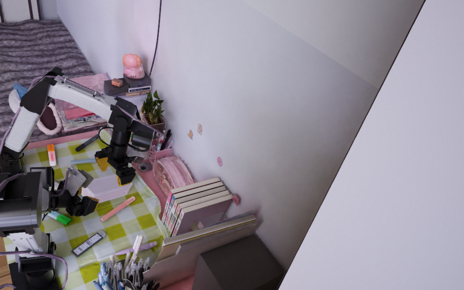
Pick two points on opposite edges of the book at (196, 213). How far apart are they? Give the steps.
Physical size ≈ 19.7 cm
Edges: (175, 225), (235, 194)
Size in pixels = sqrt((235 - 175)^2 + (225 - 194)^2) = 68 px
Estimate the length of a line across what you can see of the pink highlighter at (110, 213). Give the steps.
Physical size ≈ 10.3 cm
Edges: (101, 220), (127, 202)
Size in pixels = sqrt((127 - 101)^2 + (220 - 202)^2) = 32 px
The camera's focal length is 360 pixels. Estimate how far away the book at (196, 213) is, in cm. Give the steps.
Depth = focal length * physical size / size in pixels = 360 * 19.7 / 68 = 104.3 cm
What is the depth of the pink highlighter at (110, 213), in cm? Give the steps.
Depth = focal length * physical size / size in pixels = 360 * 10.3 / 32 = 115.9 cm
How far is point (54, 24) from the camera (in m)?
2.518
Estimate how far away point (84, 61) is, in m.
2.180
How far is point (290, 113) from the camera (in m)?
0.811
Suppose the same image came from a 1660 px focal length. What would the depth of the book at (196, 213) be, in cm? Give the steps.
Depth = focal length * physical size / size in pixels = 1660 * 19.7 / 68 = 480.9 cm
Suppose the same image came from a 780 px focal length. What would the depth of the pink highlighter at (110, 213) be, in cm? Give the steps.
Depth = focal length * physical size / size in pixels = 780 * 10.3 / 32 = 251.1 cm
